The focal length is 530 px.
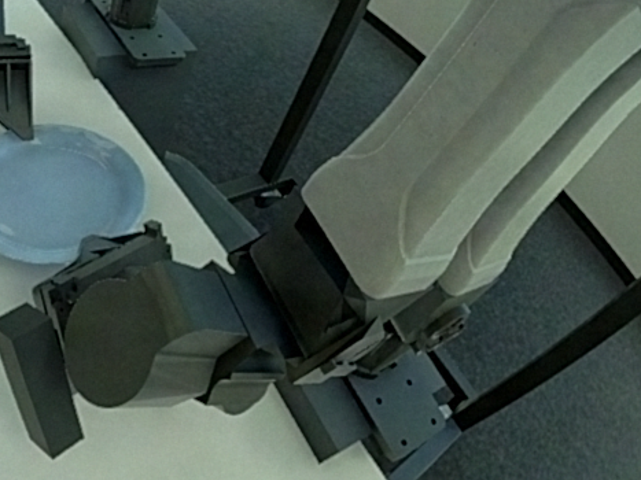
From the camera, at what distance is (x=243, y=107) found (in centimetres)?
198.4

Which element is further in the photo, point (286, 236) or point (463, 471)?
point (463, 471)

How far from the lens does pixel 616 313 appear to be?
0.955m

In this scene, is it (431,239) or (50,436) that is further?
(50,436)

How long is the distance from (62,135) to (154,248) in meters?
0.220

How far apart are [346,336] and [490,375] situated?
158.4 centimetres

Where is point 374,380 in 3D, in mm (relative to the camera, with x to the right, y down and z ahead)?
(47, 114, 428)

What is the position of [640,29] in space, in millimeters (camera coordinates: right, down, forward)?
(123, -75, 165)

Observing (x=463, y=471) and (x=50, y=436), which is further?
(x=463, y=471)

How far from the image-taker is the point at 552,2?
0.527 feet

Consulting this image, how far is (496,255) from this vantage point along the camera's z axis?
0.311m

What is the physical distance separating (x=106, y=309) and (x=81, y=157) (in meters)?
0.309

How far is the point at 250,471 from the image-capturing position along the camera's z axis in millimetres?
379

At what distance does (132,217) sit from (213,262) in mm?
213

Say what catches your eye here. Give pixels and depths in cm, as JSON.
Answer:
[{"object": "blue plate", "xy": [15, 220], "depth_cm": 39.2}]

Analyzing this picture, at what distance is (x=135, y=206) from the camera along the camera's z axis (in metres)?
0.440

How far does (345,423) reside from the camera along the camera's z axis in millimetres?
404

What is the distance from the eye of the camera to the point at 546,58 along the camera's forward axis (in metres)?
0.167
